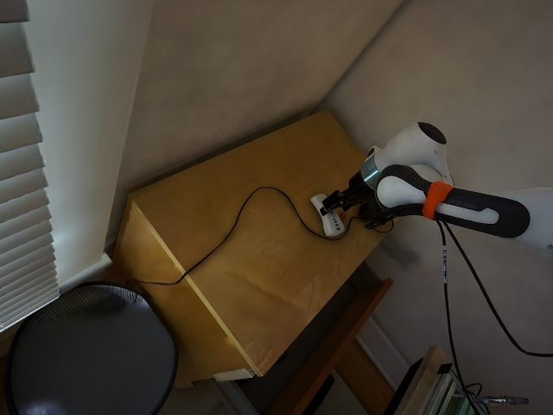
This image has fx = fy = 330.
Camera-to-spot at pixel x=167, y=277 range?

78.4 cm

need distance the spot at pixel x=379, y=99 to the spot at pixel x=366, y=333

115.7 cm

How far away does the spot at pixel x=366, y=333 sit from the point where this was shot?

168.7 cm

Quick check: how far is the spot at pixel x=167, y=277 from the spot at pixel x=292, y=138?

57.1 cm

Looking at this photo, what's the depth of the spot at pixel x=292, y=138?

106.1 cm

